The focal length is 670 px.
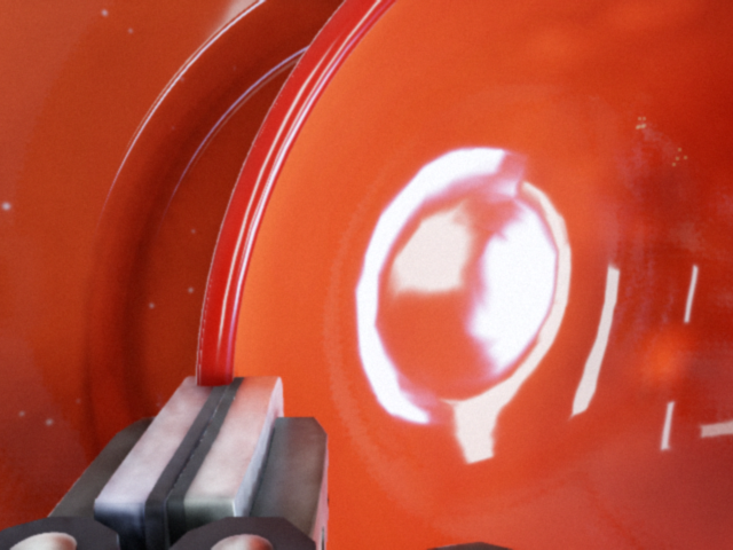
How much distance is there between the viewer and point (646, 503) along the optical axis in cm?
17.6

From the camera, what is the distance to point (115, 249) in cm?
13.8

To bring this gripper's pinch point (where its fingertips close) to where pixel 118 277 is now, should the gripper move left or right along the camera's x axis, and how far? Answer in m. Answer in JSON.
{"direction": "left", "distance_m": 0.034}

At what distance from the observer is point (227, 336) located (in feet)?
0.294

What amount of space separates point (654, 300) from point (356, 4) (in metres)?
0.134

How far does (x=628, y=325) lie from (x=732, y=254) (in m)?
0.032

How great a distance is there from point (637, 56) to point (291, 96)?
101mm

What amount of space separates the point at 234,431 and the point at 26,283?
0.071 m

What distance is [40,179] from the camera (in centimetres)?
12.3

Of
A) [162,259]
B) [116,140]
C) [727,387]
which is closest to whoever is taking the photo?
[116,140]

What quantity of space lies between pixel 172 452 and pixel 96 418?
0.079m

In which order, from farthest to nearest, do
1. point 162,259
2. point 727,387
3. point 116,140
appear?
point 727,387 → point 162,259 → point 116,140

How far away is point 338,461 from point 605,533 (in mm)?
75

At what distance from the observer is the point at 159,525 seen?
0.202 ft

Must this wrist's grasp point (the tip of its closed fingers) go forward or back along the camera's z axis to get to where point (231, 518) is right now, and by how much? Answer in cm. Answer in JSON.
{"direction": "back", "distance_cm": 4.0}

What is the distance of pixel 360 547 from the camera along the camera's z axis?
0.469 ft

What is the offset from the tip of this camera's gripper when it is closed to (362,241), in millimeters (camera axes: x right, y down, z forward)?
(18, -31, 53)

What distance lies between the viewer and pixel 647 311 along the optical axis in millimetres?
188

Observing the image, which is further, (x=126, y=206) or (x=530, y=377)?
(x=530, y=377)

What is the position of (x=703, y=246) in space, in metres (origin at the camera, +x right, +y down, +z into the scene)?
(0.090, -0.007, 0.180)

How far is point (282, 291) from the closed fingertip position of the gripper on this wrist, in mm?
40

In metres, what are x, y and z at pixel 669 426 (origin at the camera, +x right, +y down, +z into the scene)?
(0.082, 0.041, 0.183)

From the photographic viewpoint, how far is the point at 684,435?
0.181m

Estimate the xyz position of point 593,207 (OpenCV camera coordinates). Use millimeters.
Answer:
(60, -18, 180)

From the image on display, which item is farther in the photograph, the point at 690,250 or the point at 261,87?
the point at 690,250

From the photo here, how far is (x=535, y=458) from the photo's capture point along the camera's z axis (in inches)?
7.18

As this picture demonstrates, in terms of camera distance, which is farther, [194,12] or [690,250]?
[690,250]
